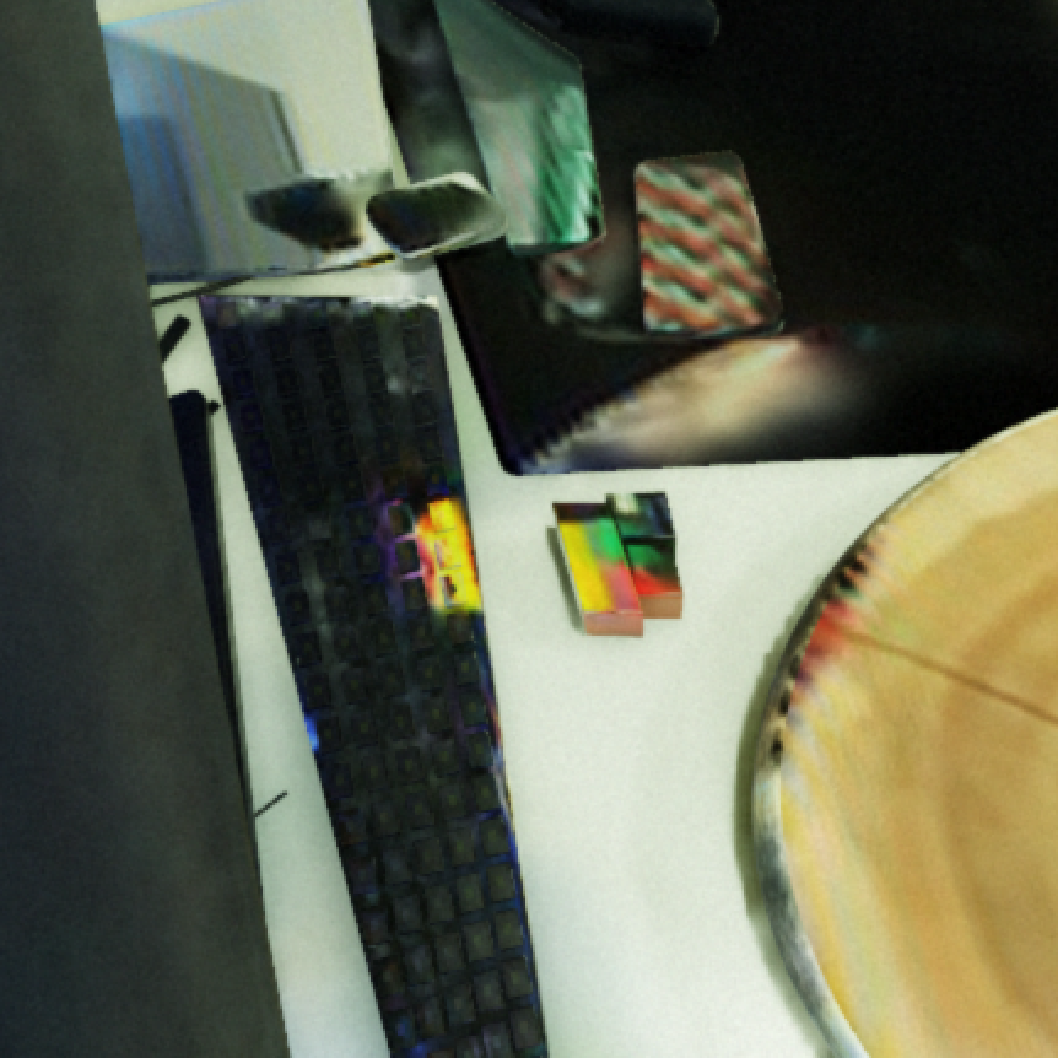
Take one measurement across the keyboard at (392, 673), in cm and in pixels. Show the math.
Actual span ≈ 8.6 cm
Edges: (297, 687), (490, 659)
Apparent span = √((490 − 297)² + (687 − 659)²) = 195 px
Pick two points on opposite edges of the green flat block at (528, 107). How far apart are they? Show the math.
Actual span ≈ 6.4 cm
Edges: (471, 125), (583, 90)
Apparent span = √((583 − 471)² + (125 − 90)²) = 117 px
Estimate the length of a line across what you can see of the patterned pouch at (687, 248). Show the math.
Actual span ≈ 6.4 cm
Edges: (638, 252), (765, 243)
Apparent span = √((765 − 638)² + (252 − 243)²) = 127 px
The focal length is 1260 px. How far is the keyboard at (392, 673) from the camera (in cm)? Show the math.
Distance from the camera = focal length × actual span ÷ apparent span = 1260 × 8.6 ÷ 195 = 55.6 cm
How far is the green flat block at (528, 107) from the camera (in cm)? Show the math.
Distance from the camera = focal length × actual span ÷ apparent span = 1260 × 6.4 ÷ 117 = 68.9 cm
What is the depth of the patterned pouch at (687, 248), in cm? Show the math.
Distance from the camera = focal length × actual span ÷ apparent span = 1260 × 6.4 ÷ 127 = 63.5 cm
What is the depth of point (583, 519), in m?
0.555
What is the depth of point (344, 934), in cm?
52.8
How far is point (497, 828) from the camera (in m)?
0.521
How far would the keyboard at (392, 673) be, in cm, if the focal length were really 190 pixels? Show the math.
Distance from the camera = focal length × actual span ÷ apparent span = 190 × 8.6 ÷ 195 = 8.4 cm
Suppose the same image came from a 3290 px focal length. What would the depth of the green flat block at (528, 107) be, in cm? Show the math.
Distance from the camera = focal length × actual span ÷ apparent span = 3290 × 6.4 ÷ 117 = 180.0 cm
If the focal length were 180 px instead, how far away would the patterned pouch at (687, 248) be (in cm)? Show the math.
Distance from the camera = focal length × actual span ÷ apparent span = 180 × 6.4 ÷ 127 = 9.1 cm
